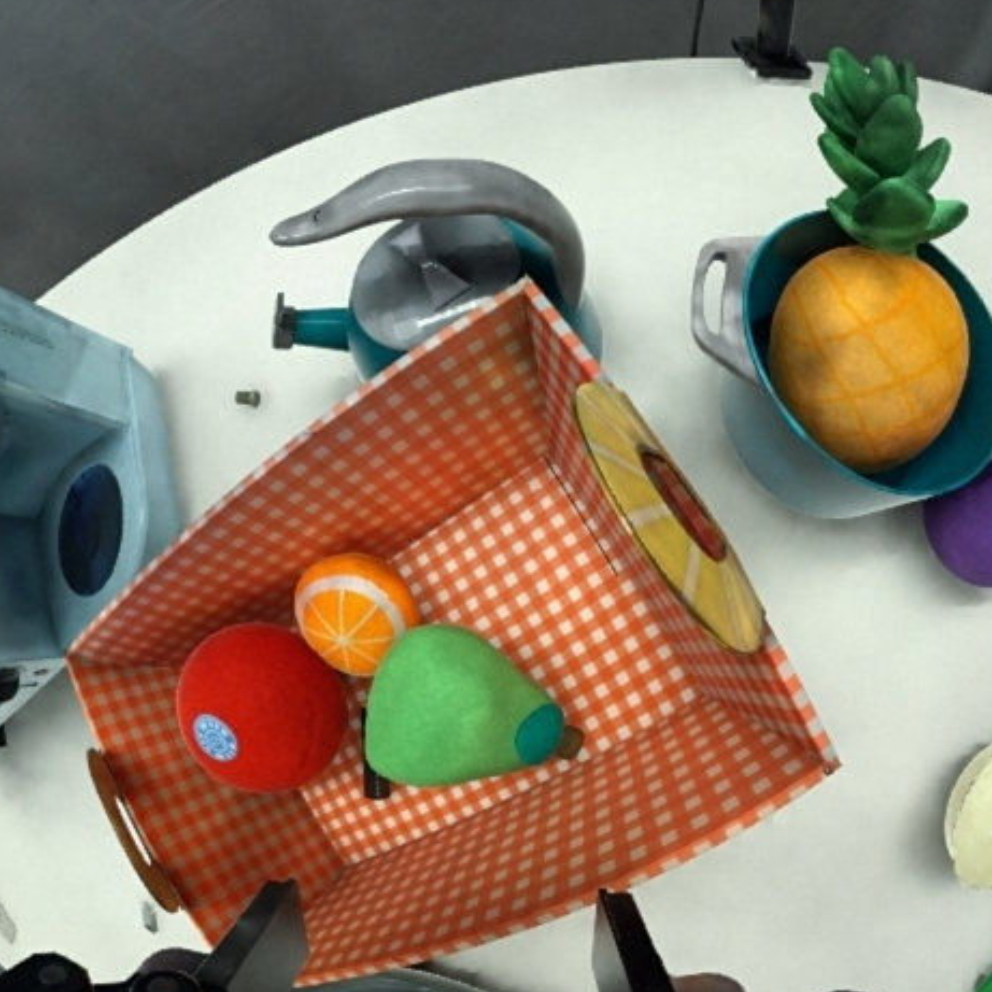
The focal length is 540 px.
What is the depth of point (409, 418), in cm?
18.3
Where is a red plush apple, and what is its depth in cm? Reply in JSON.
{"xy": [246, 709], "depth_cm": 19.3}
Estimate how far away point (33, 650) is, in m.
0.26
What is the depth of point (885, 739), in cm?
20.2
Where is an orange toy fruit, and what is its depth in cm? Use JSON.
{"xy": [351, 627], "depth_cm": 21.4}
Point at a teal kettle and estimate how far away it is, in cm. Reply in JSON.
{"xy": [427, 188], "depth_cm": 13.8}
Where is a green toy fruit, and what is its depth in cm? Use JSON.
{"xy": [431, 711], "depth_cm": 18.3}
